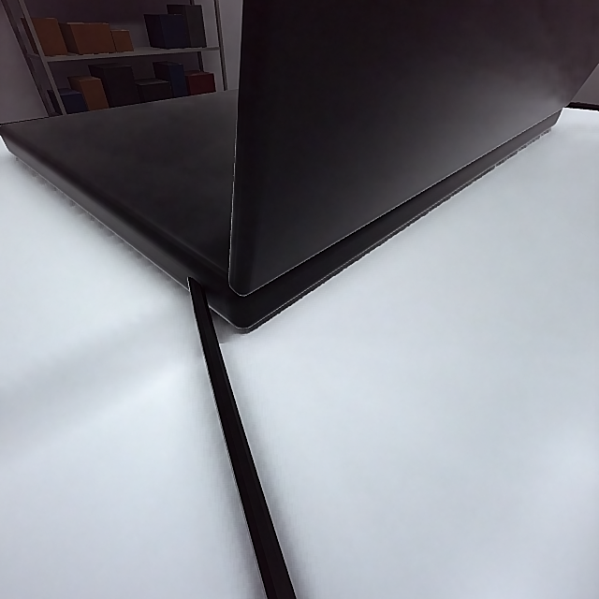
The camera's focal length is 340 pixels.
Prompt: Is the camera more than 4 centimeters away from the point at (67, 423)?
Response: Yes

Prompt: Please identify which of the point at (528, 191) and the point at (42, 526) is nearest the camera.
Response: The point at (42, 526)

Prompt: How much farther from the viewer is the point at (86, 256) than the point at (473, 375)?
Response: 4.6 centimeters

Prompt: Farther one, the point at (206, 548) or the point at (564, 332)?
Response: The point at (564, 332)

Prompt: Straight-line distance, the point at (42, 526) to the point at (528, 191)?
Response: 26.4 centimeters

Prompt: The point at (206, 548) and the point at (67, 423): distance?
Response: 5.0 centimeters

